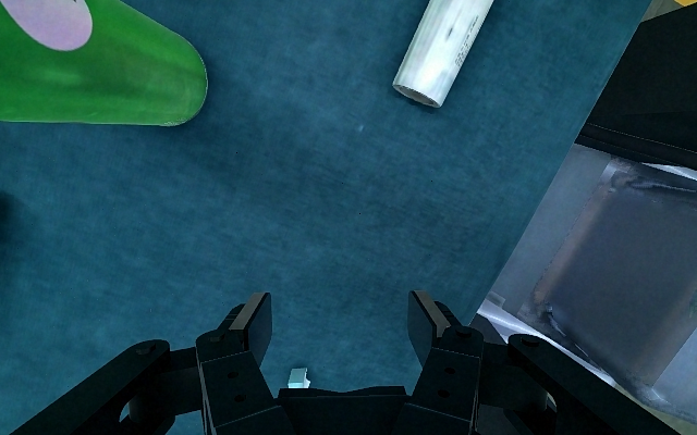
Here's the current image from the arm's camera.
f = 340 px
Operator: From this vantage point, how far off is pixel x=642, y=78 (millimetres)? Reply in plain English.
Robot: Depth: 409 mm.
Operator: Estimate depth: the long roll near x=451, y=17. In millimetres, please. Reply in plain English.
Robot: Roughly 211 mm.
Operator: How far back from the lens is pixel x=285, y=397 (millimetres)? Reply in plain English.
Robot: Looks like 80 mm.
